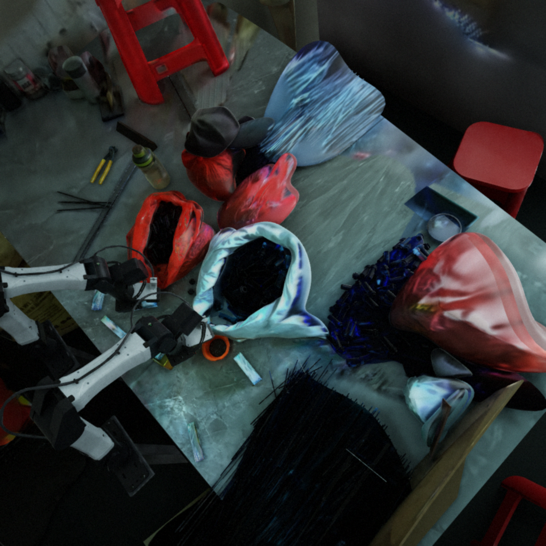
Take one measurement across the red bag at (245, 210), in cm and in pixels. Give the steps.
Actual span: about 27.7 cm
Opposite edges: (218, 227), (291, 183)
Span in the image = sqrt((291 - 218)^2 + (227 - 183)^2) = 85 px
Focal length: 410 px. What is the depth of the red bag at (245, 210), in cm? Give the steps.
Distance from the camera = focal length * actual span / span in the image = 410 * 27.7 / 85 = 133.6 cm
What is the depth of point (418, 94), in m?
2.346
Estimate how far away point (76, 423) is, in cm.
80.2
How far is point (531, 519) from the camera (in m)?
1.563
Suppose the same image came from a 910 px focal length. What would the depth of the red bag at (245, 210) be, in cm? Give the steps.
Distance from the camera = focal length * actual span / span in the image = 910 * 27.7 / 85 = 296.6 cm
